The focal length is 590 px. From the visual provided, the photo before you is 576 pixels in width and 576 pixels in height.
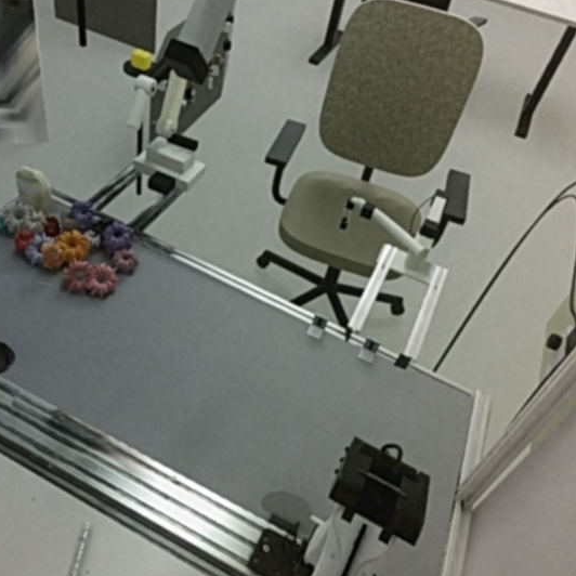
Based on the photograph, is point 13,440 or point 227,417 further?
point 227,417

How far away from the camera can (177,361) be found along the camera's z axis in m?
1.20

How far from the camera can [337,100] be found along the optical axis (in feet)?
6.79

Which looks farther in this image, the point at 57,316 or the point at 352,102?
the point at 352,102

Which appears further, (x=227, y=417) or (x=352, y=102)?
(x=352, y=102)

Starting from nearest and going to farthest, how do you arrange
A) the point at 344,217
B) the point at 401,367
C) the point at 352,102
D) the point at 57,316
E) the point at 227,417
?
the point at 227,417, the point at 57,316, the point at 401,367, the point at 344,217, the point at 352,102

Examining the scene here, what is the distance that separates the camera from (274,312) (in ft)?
4.42

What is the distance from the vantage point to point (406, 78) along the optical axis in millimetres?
1977

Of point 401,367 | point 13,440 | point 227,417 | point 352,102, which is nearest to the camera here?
point 13,440

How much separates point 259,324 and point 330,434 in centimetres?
29.2

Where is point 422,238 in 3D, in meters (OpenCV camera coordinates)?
(0.329, -0.122, 1.475)

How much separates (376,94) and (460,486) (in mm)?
1369

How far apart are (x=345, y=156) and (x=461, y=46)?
20.73 inches

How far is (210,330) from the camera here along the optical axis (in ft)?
4.18

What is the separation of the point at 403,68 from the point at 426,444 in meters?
1.29

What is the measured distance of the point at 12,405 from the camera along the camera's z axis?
105.1cm

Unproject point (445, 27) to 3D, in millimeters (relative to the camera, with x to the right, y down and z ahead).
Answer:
(493, -818, 1866)

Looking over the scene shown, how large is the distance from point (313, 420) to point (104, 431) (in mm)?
397

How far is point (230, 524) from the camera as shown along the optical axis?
0.99 metres

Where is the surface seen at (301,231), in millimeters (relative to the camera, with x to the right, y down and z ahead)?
(44, -192, 1991)

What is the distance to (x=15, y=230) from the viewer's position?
1.34 m

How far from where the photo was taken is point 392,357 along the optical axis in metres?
1.33

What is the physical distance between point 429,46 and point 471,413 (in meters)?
1.22
